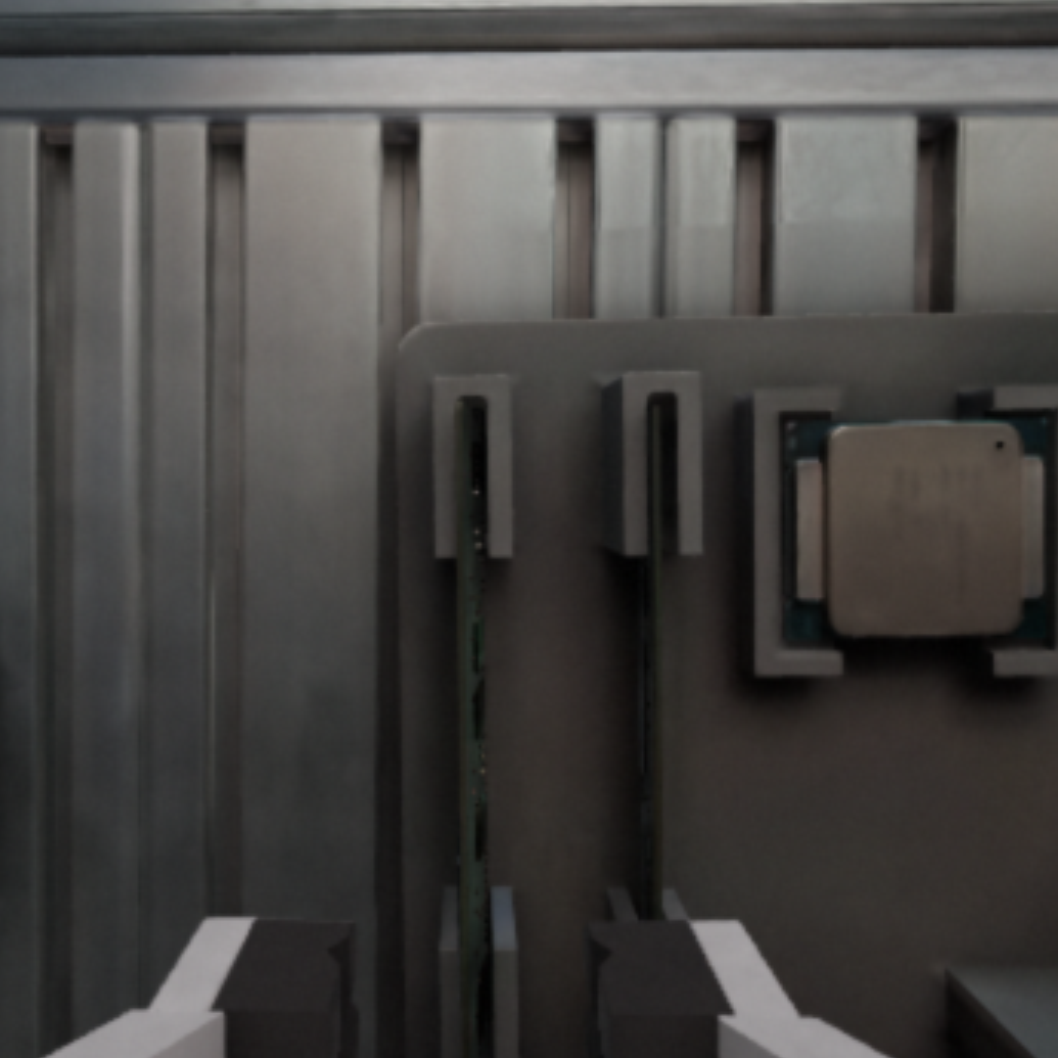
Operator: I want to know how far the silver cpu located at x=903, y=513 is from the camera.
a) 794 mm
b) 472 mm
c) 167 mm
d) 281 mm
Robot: c) 167 mm
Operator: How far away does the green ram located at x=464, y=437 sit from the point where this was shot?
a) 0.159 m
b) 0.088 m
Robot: a) 0.159 m
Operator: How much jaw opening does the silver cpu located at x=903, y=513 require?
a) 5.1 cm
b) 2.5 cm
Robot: a) 5.1 cm
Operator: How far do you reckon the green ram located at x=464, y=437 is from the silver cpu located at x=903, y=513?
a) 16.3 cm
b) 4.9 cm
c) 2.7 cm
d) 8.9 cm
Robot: d) 8.9 cm
